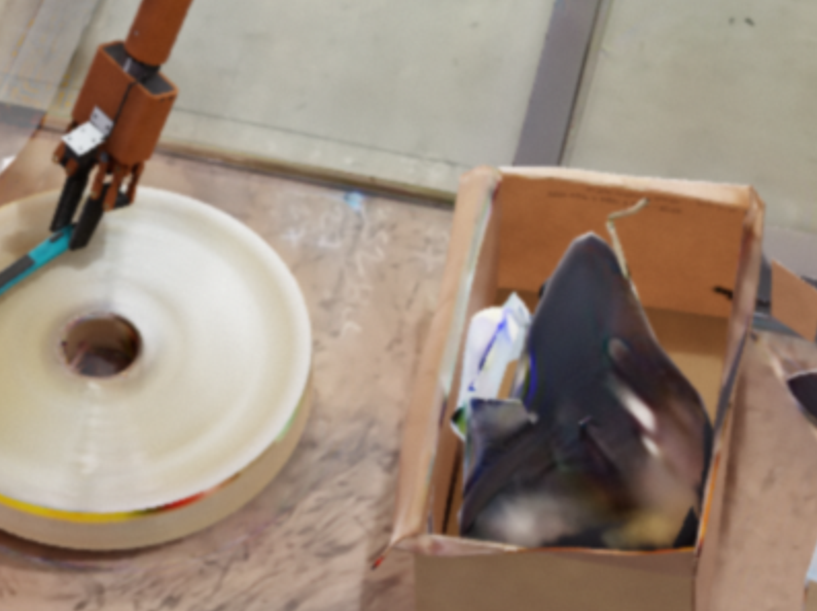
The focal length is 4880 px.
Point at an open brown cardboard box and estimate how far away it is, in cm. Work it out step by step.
Pixel: (552, 607)
Endpoints: (407, 408), (728, 453)
Apparent span = √((728 − 407)² + (453 − 408)²) = 324 px
Physical span ≈ 30.2 cm
Distance from the camera = focal length × physical span / apparent span = 4880 × 30.2 / 324 = 454.9 cm
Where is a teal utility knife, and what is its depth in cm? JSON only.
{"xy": [7, 280], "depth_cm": 462.9}
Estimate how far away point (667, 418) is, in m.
4.361
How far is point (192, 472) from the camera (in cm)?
452.6
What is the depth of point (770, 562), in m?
4.551
